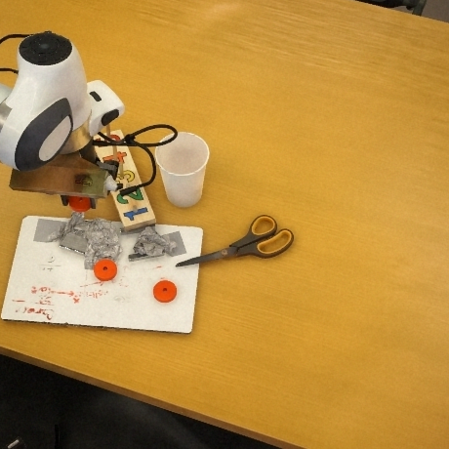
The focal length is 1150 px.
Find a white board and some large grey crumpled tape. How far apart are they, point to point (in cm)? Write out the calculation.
White board: pixel (36, 290), depth ~ 181.6 cm
Large grey crumpled tape: pixel (102, 240), depth ~ 186.0 cm
Difference across the image ~ 12.8 cm
Depth difference = 186.0 - 181.6 = 4.4 cm
Total distance = sqrt(difference across the image**2 + depth difference**2) = sqrt(12.8**2 + 4.4**2) = 13.5 cm
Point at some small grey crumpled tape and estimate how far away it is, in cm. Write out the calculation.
Position in the image: (146, 246)
Edge pixels: (136, 237), (166, 250)
Span in the image = sqrt((166 - 136)**2 + (250 - 237)**2) = 33 px
Actual span ~ 5.3 cm
Depth = focal length * actual span / span in the image = 1150 * 5.3 / 33 = 184.7 cm
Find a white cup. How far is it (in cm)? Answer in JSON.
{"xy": [175, 169], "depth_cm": 192.7}
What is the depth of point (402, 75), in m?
2.078
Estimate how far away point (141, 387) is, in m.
1.725
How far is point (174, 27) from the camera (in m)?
2.159
